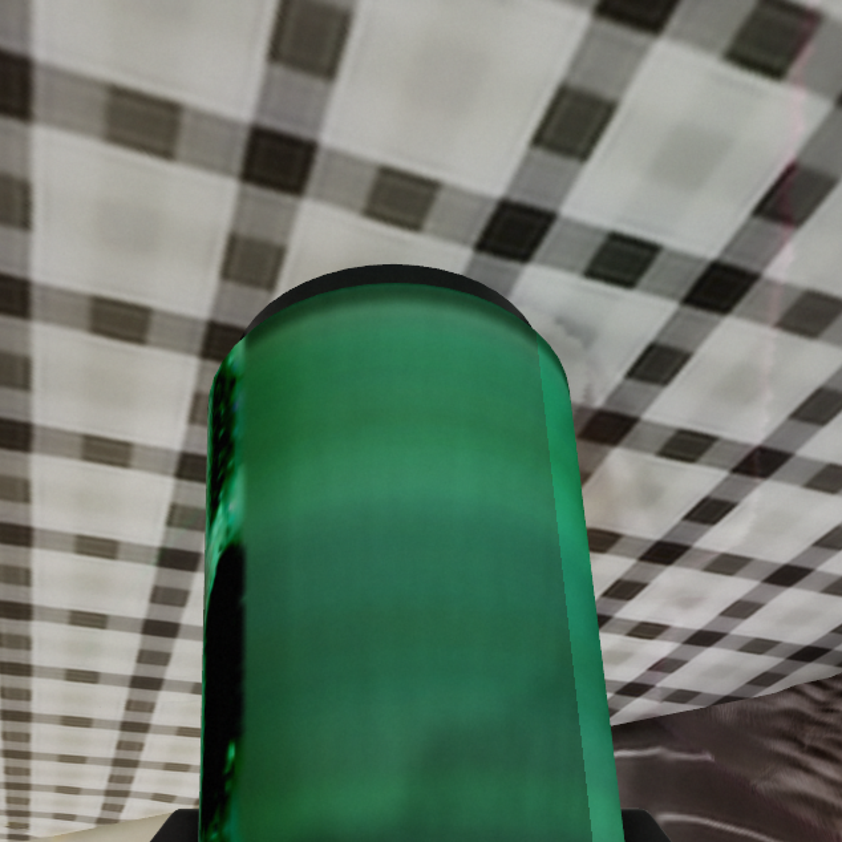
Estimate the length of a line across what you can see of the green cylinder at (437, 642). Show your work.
Real size ≈ 4.2 cm
Edge pixels: (203, 642), (600, 642)
Size in pixels = 600 − 203 = 397 px
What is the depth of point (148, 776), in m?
0.383
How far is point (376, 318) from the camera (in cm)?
10.3
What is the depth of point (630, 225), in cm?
15.3
